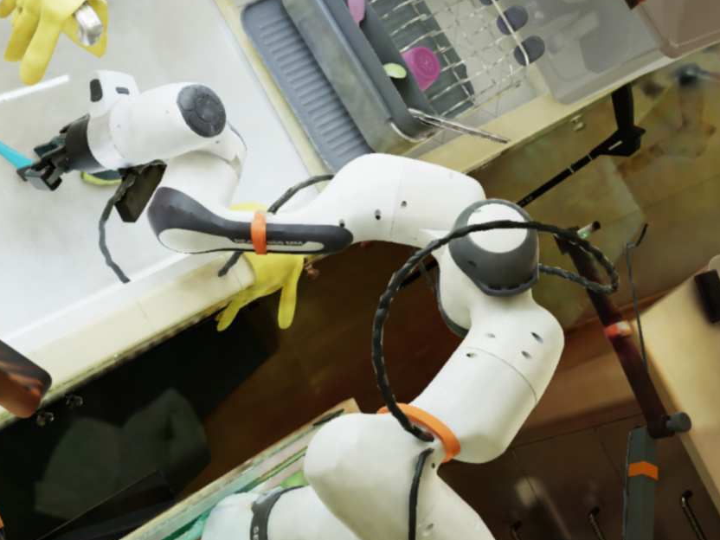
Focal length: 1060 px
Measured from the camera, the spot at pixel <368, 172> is 4.4 ft away.
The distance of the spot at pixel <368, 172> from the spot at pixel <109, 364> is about 1.5 ft.
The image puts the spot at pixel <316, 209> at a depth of 4.3 ft.
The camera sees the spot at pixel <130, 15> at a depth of 5.4 ft.
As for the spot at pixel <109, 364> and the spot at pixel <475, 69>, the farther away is the spot at pixel <475, 69>.
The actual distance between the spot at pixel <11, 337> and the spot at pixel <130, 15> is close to 2.0 ft.
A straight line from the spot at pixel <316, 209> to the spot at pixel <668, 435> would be 1.9 ft long.
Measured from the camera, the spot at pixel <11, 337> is 4.2 ft away.
